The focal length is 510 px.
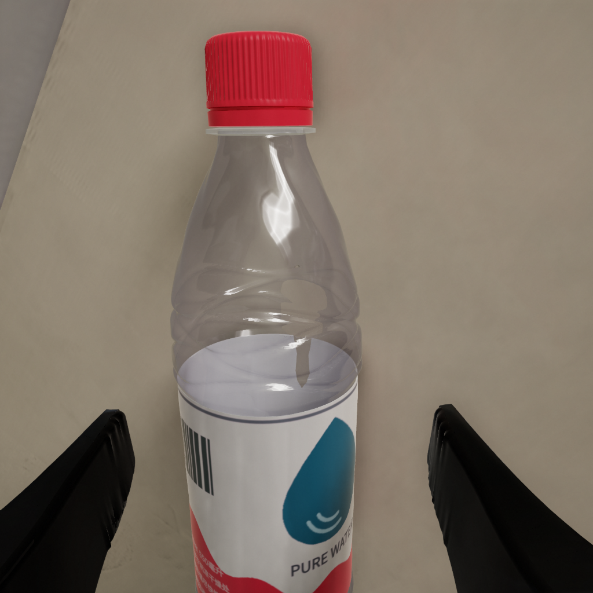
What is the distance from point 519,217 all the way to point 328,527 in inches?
4.57

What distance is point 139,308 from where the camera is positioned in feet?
0.750

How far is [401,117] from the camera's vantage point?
0.525 feet

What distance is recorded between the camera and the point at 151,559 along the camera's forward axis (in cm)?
28.5

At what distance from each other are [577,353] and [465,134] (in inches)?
3.07

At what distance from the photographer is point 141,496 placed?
0.271 metres

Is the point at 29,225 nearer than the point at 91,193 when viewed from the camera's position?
No

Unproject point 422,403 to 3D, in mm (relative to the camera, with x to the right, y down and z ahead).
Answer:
(47, 40, 189)

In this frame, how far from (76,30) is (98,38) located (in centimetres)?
1.1

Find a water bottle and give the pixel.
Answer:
(257, 336)

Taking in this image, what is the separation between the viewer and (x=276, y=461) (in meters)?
0.150

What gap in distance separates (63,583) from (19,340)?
19.5 centimetres

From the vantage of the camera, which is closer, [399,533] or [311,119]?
[311,119]

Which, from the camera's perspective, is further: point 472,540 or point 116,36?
point 116,36

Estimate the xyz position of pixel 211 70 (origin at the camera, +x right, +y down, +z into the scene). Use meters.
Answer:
(-0.023, -0.061, 0.136)

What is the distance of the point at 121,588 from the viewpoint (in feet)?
1.005

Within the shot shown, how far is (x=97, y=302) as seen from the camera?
0.238 metres

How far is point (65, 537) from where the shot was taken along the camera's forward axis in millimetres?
107
